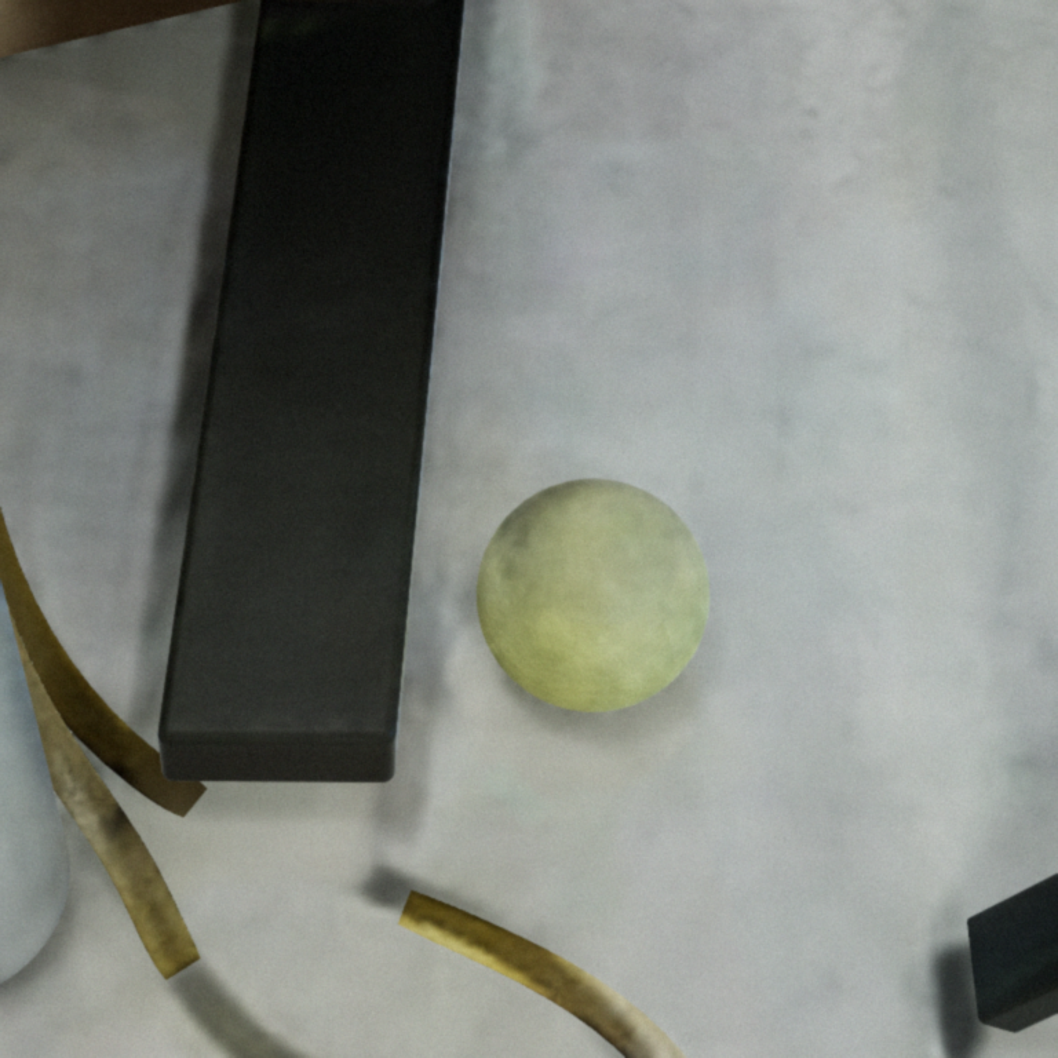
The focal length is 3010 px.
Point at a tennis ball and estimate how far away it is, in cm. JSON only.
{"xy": [604, 633], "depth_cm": 80.5}
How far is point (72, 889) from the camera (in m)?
0.82
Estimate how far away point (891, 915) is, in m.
0.82
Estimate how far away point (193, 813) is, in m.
0.83
